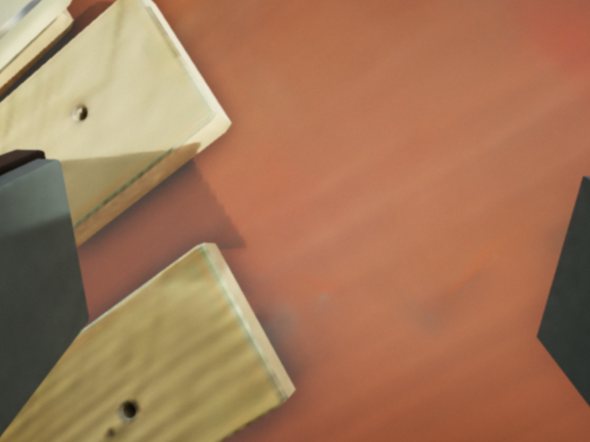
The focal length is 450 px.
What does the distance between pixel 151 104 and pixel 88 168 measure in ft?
0.09

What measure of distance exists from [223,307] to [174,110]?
0.06 m

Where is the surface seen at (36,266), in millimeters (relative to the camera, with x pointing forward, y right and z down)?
(60, -35, 6)

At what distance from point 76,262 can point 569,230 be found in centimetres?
7.6

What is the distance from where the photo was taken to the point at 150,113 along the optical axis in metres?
0.13

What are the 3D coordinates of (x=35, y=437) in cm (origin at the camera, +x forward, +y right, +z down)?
(12.9, -7.5, 6.3)

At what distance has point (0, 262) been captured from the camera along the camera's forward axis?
0.174ft

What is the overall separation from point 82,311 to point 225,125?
0.244ft

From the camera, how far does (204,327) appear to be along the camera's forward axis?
4.60 inches

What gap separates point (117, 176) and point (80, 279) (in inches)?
2.50

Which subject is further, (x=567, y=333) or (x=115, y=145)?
(x=115, y=145)

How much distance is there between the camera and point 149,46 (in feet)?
0.43

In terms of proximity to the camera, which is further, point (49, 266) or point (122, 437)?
point (122, 437)

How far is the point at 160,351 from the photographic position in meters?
0.12

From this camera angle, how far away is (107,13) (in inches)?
5.34

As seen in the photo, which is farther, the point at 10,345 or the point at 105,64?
the point at 105,64

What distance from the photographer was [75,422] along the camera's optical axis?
0.411ft

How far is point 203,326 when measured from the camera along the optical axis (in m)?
0.12

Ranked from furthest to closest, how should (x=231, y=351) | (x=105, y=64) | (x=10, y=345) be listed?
(x=105, y=64) > (x=231, y=351) > (x=10, y=345)

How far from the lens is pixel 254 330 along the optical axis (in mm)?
115

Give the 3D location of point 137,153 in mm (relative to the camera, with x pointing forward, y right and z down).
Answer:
(129, -46, -20)

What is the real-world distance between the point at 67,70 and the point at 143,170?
0.04 metres

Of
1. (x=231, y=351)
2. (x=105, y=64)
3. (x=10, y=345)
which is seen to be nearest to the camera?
(x=10, y=345)
